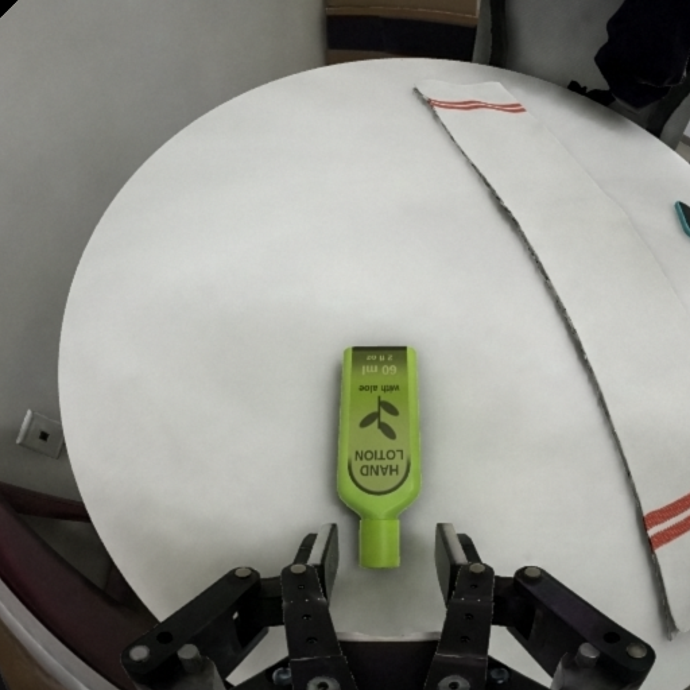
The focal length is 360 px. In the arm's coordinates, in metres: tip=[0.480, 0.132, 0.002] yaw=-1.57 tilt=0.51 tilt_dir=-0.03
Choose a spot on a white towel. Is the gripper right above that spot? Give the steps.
White towel: pixel (652, 427)
Spot straight below the gripper: (386, 539)
Offset right in the image ~ 0.181 m
Offset up in the image ~ 0.055 m
Image right, in the arm's axes = (cos(yaw), sin(yaw)) = (cos(-1.57), sin(-1.57)) = (0.001, -1.000)
Image up, in the arm's axes = (-sin(yaw), cos(yaw)) = (1.000, 0.001)
Move = offset right * image right + offset up * image up = 0.181 * (0.001, -1.000) + 0.055 * (1.000, 0.001) = (0.055, -0.181) m
New position = tip + move = (0.480, 0.132) + (0.055, -0.181) = (0.535, -0.049) m
Length of the move = sqrt(0.055**2 + (-0.181)**2) = 0.189 m
Lined up (within 0.02 m)? 0.189 >= 0.02, so no
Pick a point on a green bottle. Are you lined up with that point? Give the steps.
Green bottle: pixel (369, 445)
Spot straight below the gripper: (386, 539)
Offset right in the image ~ -0.008 m
Offset up in the image ~ 0.046 m
Image right, in the arm's axes = (cos(yaw), sin(yaw)) = (cos(-1.57), sin(-1.57)) = (0.001, -1.000)
Image up, in the arm's axes = (-sin(yaw), cos(yaw)) = (1.000, 0.001)
Move = offset right * image right + offset up * image up = -0.008 * (0.001, -1.000) + 0.046 * (1.000, 0.001) = (0.046, 0.008) m
New position = tip + move = (0.480, 0.132) + (0.046, 0.008) = (0.526, 0.140) m
Length of the move = sqrt(0.046**2 + 0.008**2) = 0.047 m
Lined up (within 0.02 m)? 0.047 >= 0.02, so no
